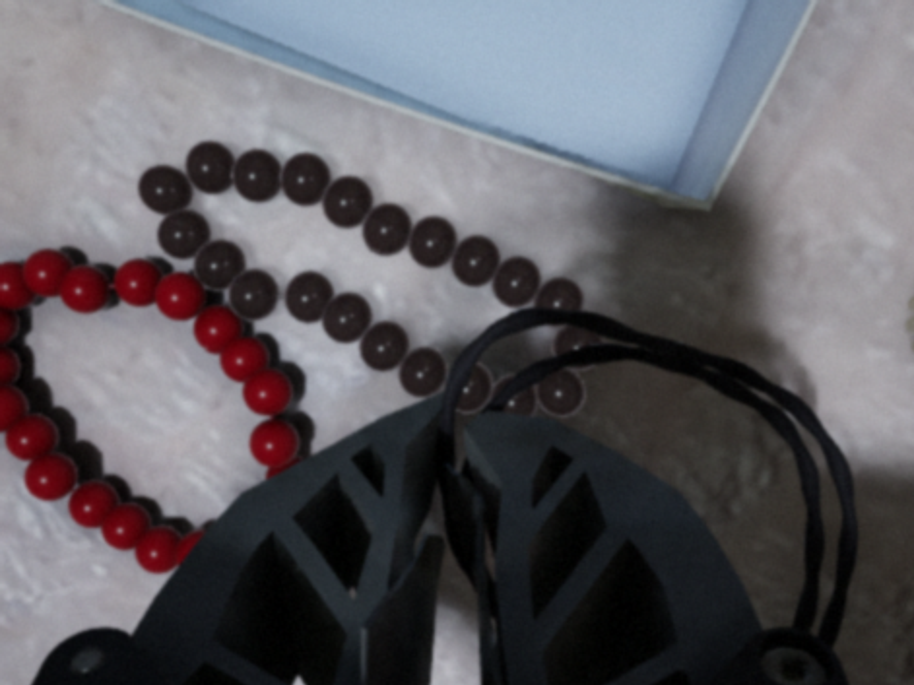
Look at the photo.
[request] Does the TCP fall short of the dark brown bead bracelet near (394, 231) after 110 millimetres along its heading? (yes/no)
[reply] No
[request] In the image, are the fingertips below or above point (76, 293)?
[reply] The fingertips appear below point (76, 293) in the image.
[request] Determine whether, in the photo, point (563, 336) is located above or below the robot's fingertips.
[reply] Point (563, 336) appears above the robot's fingertips in the photo.
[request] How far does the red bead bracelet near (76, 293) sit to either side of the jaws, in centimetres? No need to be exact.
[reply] Maybe 8 centimetres left.
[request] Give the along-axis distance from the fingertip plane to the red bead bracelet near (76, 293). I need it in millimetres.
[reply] Close to 57 millimetres.
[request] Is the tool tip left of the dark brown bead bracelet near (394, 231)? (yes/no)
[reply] No
